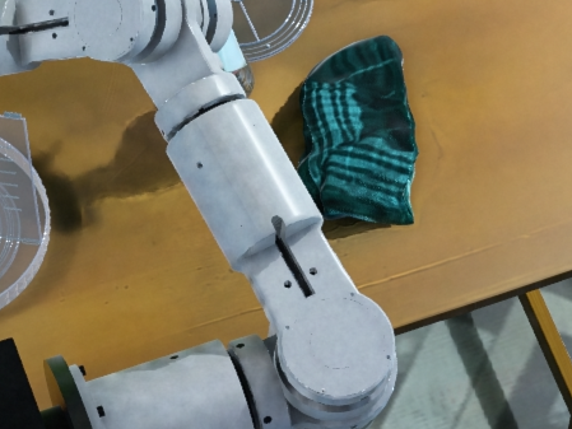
Prompt: Which object has the greater depth, the spot at (274,261) or the green plaid cloth at (363,153)? Tell me briefly.
Response: I'd go with the green plaid cloth at (363,153).

Prompt: Depth ordering question: the spot at (409,18) in front of the spot at (3,424) relative to the camera? Yes or no?
Response: no

Prompt: What's the straight distance from the green plaid cloth at (363,153) over to the spot at (568,40)? Tell me briefly.
Response: The distance is about 1ft.

